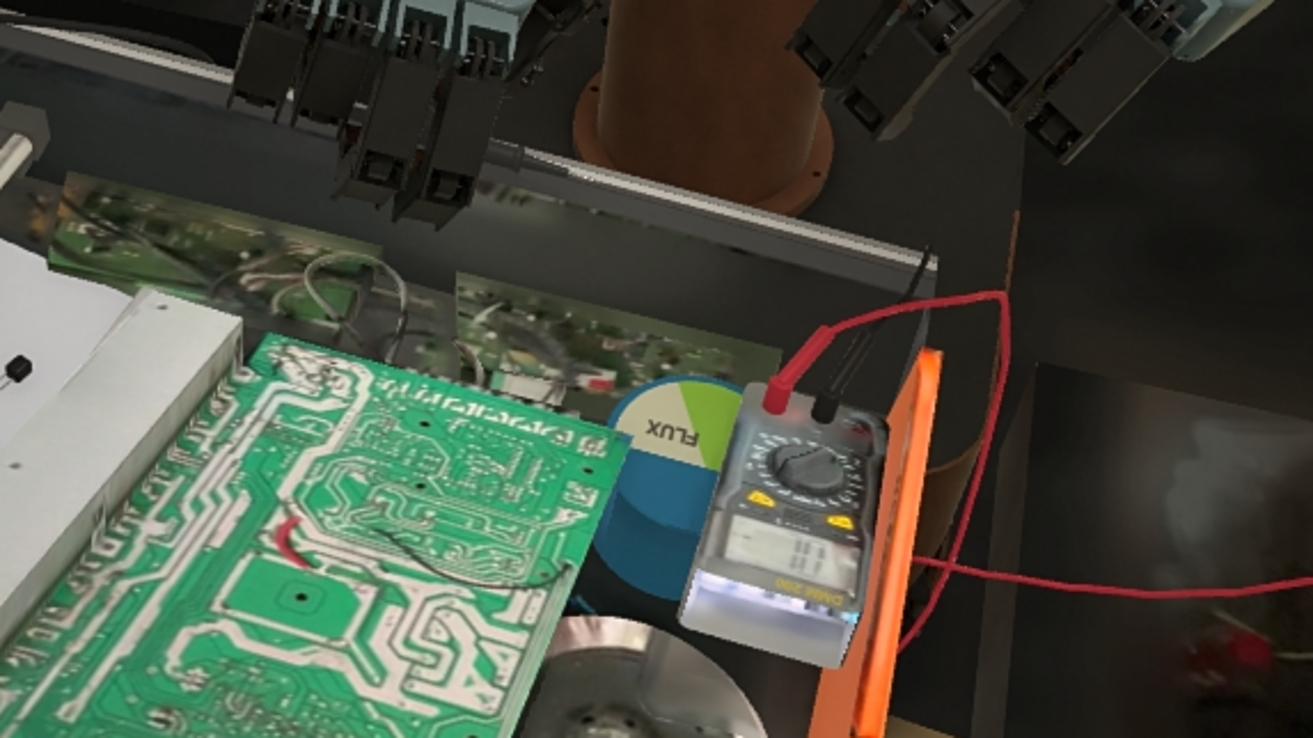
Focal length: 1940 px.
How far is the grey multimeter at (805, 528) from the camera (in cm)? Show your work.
Actual span: about 6.3 cm
Endpoints: (710, 501), (873, 548)
Span in pixels = sqrt((873 - 710)^2 + (548 - 501)^2) = 170 px
Depth = focal length * actual span / span in pixels = 1940 * 6.3 / 170 = 71.9 cm
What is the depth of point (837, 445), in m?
0.778
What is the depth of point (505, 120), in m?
1.429
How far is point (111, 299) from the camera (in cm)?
86.4
